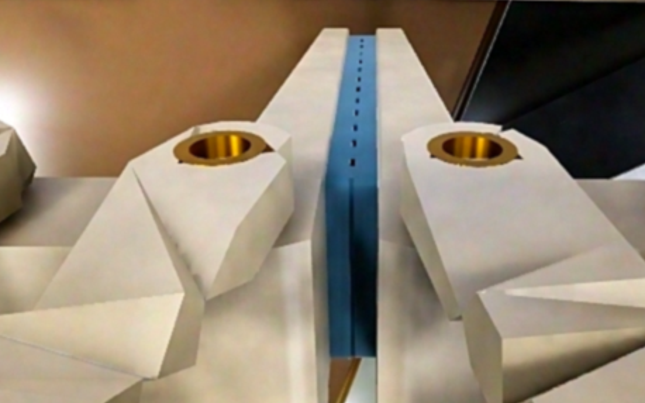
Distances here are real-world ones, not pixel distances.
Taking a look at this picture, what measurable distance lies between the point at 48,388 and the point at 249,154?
20 millimetres

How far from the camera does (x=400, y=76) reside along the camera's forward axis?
0.074 meters

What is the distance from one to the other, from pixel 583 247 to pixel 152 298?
0.020 meters

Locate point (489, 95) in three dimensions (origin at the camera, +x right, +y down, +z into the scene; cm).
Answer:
(24.2, -15.4, 87.3)

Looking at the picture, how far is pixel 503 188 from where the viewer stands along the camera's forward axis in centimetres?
3.5

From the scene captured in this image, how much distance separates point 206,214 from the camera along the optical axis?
0.110ft

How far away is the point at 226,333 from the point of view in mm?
42

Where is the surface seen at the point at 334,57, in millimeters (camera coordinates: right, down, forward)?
(2, -19, 82)

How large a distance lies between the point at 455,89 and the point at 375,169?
0.065 meters

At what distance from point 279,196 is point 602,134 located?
2.367 ft

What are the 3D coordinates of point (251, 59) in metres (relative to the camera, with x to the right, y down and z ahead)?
(-0.013, -0.026, 0.112)

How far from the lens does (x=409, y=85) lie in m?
0.070

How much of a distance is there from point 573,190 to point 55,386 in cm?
2.7

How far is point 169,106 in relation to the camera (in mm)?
117

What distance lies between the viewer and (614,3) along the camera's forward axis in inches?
31.46

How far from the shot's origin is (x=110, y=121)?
12.0 cm

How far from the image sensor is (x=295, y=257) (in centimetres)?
4.0
